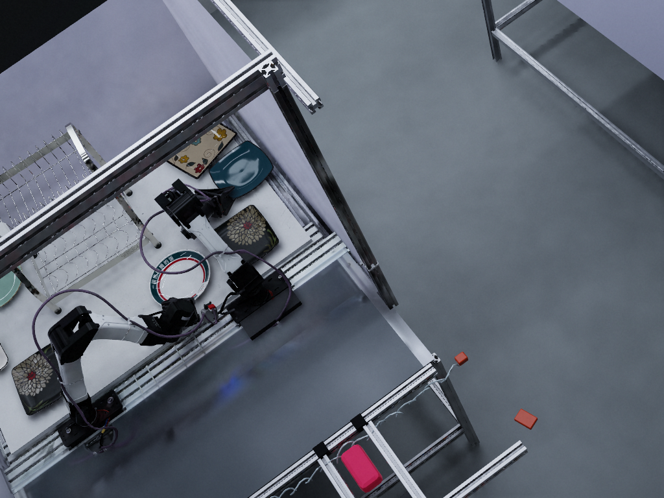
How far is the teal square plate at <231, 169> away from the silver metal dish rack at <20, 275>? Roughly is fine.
about 0.7 m
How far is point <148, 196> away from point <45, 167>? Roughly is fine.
about 0.4 m
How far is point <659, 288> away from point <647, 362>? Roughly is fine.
about 0.3 m
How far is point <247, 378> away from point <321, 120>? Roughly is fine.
about 1.7 m
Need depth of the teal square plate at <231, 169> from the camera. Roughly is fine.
about 2.9 m
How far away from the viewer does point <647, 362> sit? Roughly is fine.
about 3.0 m
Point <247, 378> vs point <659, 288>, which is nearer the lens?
point <247, 378>
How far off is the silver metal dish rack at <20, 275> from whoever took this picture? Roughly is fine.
about 2.7 m
